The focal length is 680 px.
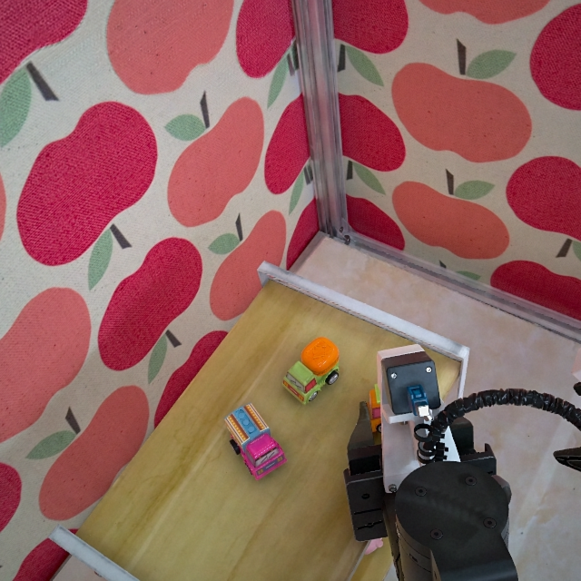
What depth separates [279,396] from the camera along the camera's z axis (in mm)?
581

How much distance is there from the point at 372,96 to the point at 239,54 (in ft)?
0.695

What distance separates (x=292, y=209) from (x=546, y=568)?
602 mm

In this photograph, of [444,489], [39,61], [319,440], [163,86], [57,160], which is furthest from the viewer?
[163,86]

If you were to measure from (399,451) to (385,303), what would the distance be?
59.9 centimetres

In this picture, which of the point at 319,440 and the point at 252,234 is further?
the point at 252,234

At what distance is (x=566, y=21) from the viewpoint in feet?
2.302

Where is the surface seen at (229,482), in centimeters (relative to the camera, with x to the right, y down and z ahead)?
(-4.8, 15.2, 54.1)

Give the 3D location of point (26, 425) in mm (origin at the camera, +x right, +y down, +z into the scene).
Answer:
(-286, 146, 742)

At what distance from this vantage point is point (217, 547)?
1.678 feet

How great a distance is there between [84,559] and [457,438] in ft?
0.918

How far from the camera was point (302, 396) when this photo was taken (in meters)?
0.562

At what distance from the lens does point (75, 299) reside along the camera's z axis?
73.8cm

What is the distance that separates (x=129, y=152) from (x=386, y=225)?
1.704ft

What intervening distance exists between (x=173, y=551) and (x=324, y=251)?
0.662 m

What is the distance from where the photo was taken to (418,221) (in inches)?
42.12

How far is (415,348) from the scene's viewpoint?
17.55 inches

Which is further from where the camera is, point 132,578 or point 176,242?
point 176,242

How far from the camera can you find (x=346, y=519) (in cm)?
51.3

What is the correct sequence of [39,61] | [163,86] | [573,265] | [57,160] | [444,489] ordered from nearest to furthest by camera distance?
1. [444,489]
2. [39,61]
3. [57,160]
4. [163,86]
5. [573,265]

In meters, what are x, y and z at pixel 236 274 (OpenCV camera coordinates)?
(-0.079, -0.023, 0.996)

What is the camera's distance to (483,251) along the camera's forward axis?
1.035m

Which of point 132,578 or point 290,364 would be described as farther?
point 290,364
